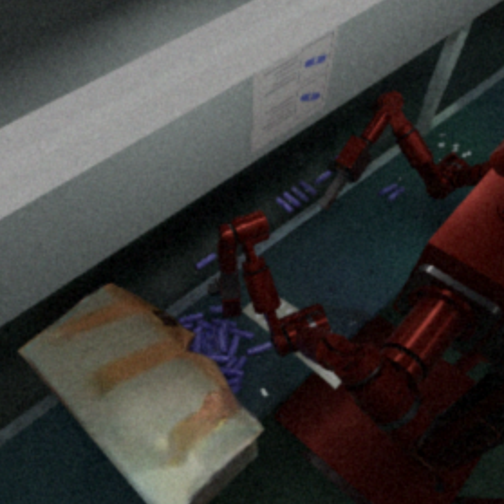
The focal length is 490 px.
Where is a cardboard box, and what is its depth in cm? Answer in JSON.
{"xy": [102, 353], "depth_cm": 104.9}
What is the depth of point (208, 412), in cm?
96.6
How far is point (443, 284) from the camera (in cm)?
78.7
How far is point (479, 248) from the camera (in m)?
0.794
